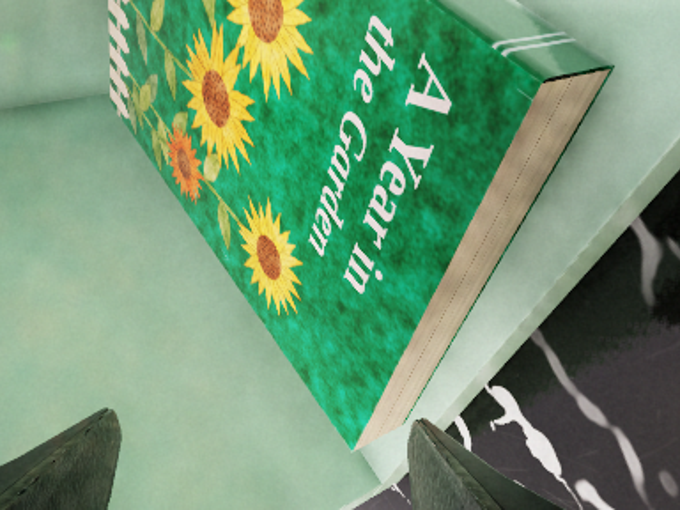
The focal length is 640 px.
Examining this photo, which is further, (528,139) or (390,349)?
(390,349)

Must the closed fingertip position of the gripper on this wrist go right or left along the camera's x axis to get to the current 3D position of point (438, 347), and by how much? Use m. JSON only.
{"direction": "right", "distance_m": 0.044}

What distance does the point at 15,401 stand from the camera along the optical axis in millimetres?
211

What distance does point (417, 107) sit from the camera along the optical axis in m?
0.133

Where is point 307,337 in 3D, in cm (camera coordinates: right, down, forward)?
(-1.0, 2.6, 20.0)

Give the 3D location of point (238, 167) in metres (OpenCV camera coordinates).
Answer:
(-0.033, -0.029, 0.206)

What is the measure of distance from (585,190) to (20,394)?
18.9 centimetres

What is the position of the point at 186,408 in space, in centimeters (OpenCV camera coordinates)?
(-5.5, 5.5, 22.7)

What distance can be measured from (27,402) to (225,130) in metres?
0.115

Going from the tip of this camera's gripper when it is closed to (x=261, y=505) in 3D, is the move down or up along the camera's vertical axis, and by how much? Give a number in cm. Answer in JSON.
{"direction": "down", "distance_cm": 4.9}

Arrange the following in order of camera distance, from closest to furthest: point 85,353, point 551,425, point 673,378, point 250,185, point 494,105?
point 494,105 → point 673,378 → point 551,425 → point 250,185 → point 85,353

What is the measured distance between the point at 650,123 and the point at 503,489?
0.070 metres

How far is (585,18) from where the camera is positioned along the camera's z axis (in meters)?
0.122

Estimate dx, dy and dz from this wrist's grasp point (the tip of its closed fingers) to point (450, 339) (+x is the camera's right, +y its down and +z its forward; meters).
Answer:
(0.048, -0.012, 0.033)

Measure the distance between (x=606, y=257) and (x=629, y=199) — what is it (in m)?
0.028

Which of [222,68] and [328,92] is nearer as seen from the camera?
[328,92]

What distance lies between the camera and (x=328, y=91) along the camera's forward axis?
156mm

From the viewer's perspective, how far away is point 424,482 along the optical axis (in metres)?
0.130

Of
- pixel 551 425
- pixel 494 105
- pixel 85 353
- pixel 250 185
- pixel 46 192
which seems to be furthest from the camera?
pixel 46 192

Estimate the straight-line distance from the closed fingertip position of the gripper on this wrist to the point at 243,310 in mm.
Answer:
122

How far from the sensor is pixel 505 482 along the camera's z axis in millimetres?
101

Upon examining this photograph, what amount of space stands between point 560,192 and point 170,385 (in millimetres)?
156

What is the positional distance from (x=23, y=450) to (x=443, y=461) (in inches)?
6.02

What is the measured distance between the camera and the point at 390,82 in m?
0.138

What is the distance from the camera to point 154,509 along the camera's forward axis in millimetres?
202

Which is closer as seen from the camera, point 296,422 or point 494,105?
point 494,105

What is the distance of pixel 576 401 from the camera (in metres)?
0.170
